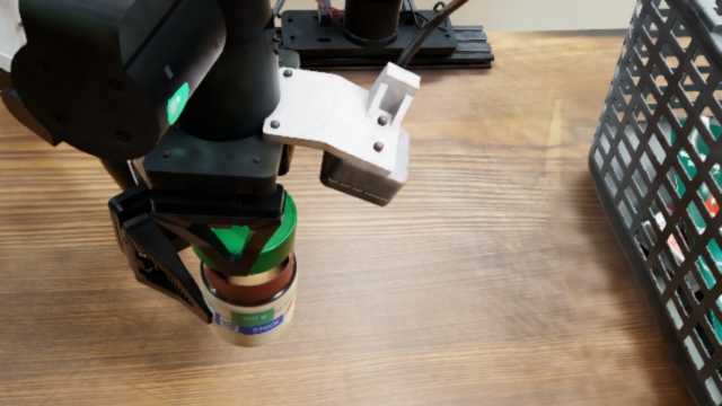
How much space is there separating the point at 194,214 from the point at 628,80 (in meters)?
0.43

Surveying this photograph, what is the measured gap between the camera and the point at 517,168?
2.521 ft

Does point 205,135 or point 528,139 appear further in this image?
point 528,139

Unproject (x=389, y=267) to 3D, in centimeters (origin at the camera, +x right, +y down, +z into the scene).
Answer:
(2.7, 6.1, 67.3)

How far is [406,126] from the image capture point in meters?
0.79

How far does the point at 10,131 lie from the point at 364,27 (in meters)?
0.38

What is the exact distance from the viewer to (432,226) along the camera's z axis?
708 mm

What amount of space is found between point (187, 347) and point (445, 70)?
0.45 meters

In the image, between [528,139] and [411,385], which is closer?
[411,385]

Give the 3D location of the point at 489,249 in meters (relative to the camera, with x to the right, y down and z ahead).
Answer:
(0.125, 0.046, 0.698)

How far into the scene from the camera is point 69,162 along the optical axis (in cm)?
71.0

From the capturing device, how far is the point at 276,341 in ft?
2.02

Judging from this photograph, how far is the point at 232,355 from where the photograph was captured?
602 mm

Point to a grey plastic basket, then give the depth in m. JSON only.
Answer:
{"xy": [646, 177], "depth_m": 0.622}

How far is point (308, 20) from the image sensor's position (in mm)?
826

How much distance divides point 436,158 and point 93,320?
0.38m

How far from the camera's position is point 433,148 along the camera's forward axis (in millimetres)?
774

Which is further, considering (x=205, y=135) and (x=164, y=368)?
(x=164, y=368)
